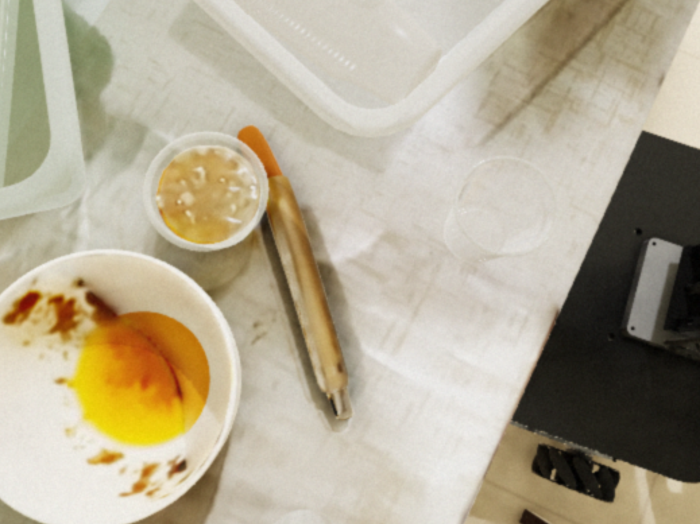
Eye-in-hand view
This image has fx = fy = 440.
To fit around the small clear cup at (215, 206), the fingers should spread 2 inches.
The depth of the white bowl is 8 inches.
